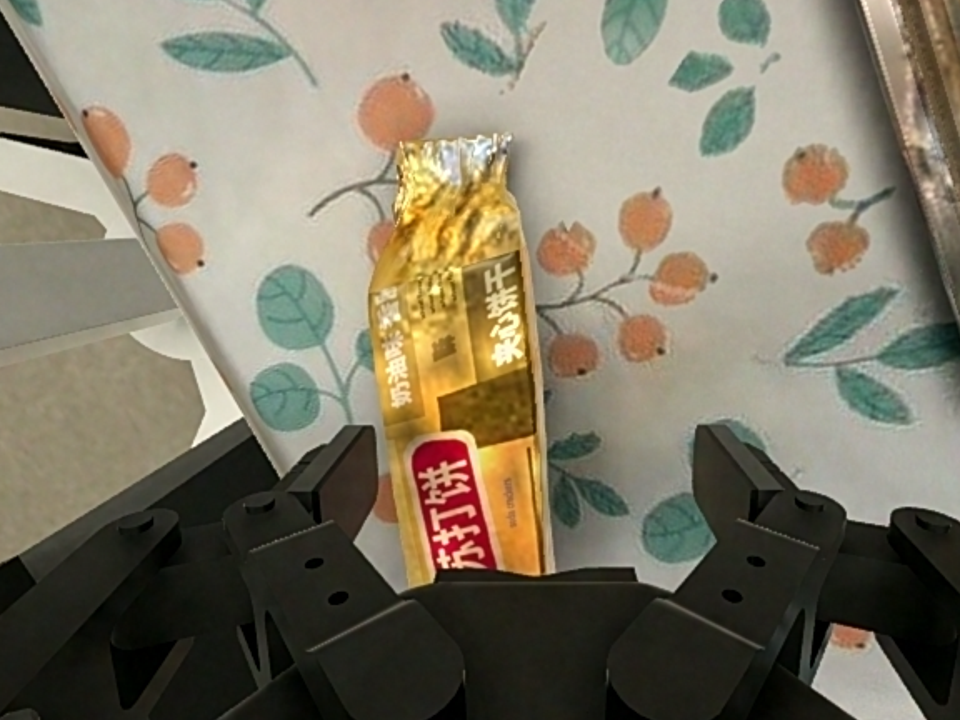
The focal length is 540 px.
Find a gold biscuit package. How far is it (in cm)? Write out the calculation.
Location: (455, 444)
Edge pixels: (375, 368), (539, 351)
Size in the image = √((539 − 375)² + (368 − 351)²) = 165 px
Actual size ≈ 5.7 cm
Distance from the camera = focal length × actual size ÷ size in the image = 540 × 5.7 ÷ 165 = 18.7 cm
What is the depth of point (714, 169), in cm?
20.5
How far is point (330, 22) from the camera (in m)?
0.202
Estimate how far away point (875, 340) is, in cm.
21.4
